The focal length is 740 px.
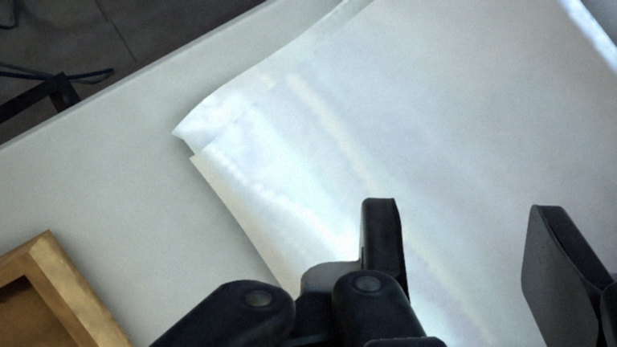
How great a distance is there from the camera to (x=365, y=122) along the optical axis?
32.0cm

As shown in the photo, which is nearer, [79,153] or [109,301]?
[79,153]

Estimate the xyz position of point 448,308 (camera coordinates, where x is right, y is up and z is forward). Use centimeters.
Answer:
(6.5, -6.3, 34.6)

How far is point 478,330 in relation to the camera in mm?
350

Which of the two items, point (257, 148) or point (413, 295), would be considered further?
point (413, 295)

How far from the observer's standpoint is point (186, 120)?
0.31 m

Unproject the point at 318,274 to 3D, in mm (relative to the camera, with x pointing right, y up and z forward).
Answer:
(2, -19, 139)

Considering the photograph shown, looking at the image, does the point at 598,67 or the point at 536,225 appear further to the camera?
the point at 598,67

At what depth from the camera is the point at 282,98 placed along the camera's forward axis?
0.32 meters

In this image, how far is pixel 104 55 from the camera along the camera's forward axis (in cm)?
119.1

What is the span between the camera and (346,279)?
0.13 meters

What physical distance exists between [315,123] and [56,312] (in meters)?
0.14

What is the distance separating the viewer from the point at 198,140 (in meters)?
0.31

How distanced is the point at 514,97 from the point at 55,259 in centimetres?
21.4

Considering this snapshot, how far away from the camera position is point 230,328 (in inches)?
4.40

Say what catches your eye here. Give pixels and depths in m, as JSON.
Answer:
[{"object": "wooden tray wall", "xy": [59, 284], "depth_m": 0.329}]

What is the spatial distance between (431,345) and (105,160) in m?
0.26

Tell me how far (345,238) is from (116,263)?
10.9 centimetres
